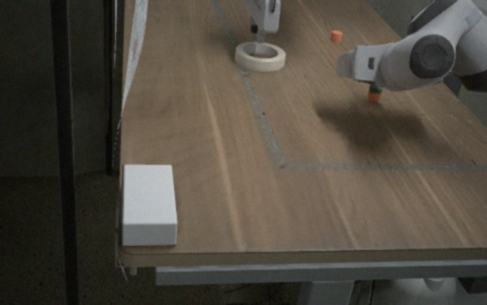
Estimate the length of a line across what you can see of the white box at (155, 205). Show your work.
Real size: about 7.4 cm
Edge pixels: (121, 205), (175, 205)
Size in pixels = 175 - 121 = 54 px
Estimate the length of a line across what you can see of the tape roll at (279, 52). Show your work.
Real size: about 11.3 cm
Edge pixels: (235, 54), (285, 59)
Size in pixels = sqrt((285 - 235)^2 + (59 - 54)^2) = 50 px
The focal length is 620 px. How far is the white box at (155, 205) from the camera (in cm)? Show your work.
Distance = focal length * real size / size in pixels = 620 * 7.4 / 54 = 85.0 cm
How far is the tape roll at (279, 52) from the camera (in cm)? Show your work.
Distance = focal length * real size / size in pixels = 620 * 11.3 / 50 = 140.1 cm
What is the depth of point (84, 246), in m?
2.09
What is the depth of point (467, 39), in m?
1.01
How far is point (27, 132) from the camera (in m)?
2.29
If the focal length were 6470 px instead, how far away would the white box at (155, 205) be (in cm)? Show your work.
Distance = focal length * real size / size in pixels = 6470 * 7.4 / 54 = 886.6 cm
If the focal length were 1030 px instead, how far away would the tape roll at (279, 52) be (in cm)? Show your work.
Distance = focal length * real size / size in pixels = 1030 * 11.3 / 50 = 232.8 cm
